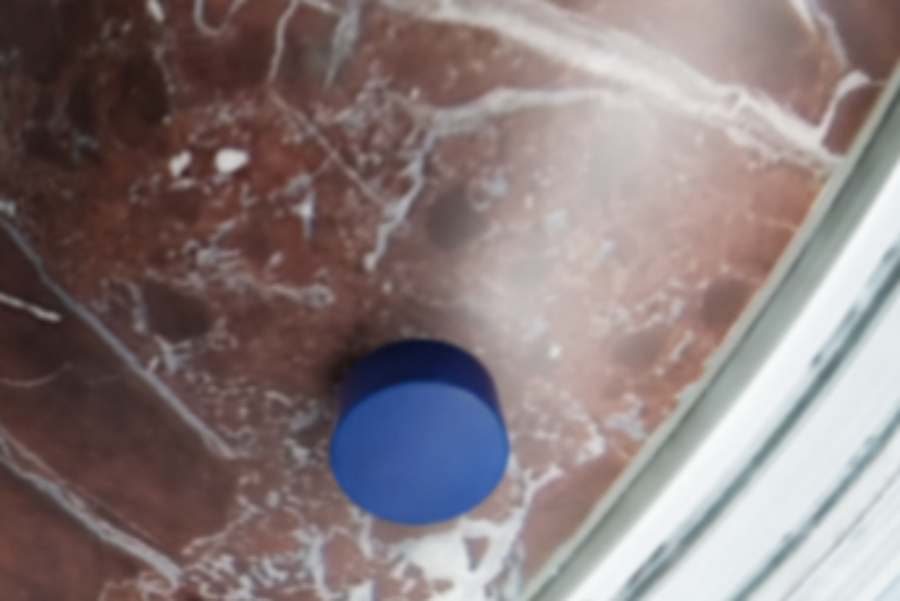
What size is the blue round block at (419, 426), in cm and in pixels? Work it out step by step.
True size ≈ 3.3 cm
Edges: (419, 338), (419, 524)
Apparent size = 524 - 338 = 186 px
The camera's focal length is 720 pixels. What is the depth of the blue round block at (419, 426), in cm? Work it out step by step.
Distance = focal length * true size / apparent size = 720 * 3.3 / 186 = 12.8 cm
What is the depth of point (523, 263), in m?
0.12
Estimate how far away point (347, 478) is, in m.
0.12
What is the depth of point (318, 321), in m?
0.12
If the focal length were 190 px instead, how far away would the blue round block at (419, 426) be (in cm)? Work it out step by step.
Distance = focal length * true size / apparent size = 190 * 3.3 / 186 = 3.4 cm
